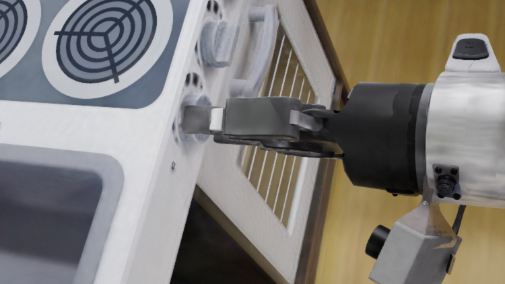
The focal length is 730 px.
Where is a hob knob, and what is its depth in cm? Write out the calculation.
Location: (220, 56)
Opposite edges: (215, 67), (222, 21)
Span in pixels = √((222 - 215)² + (67 - 21)²) = 47 px
True span ≈ 3.9 cm
Depth = focal length × true span / span in pixels = 730 × 3.9 / 47 = 60.6 cm
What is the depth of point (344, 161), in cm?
49.2
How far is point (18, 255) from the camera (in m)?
0.594
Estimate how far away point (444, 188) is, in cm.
44.3
